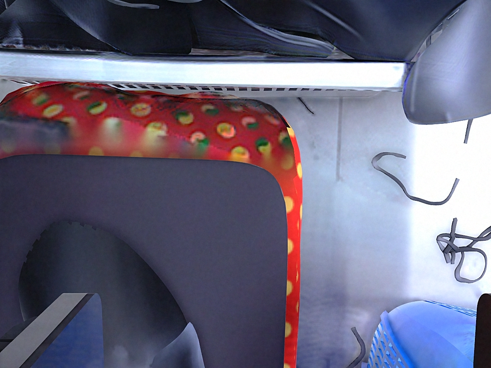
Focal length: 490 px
Q1. To center the gripper on the dark grey curved sheet near (x=152, y=7), go left or right? Tell me briefly.
A1. Left, as far as I can tell.

Q2. Is the separation between the spot at (x=118, y=242) and the tool tip below 200 millimetres? Answer yes or no.
A2. No.

Q3. Is the gap between the fingertips and the spot at (x=344, y=26) smaller than 500 millimetres? Answer yes or no.
A3. Yes.

Q4. In this image, how far are the gripper's fingertips from the spot at (x=68, y=280)? Tell me briefly.
A4. The spot at (x=68, y=280) is 286 millimetres away.

Q5. Self-check: in my camera frame, up or down to aim at the dark grey curved sheet near (x=152, y=7)? Tell me briefly.
A5. Up in the wrist-cam view.

Q6. How far is the dark grey curved sheet near (x=152, y=7) in front of your fingers, counting only the direction they point? Tell me briefly.
A6. Roughly 220 millimetres ahead of the tips.

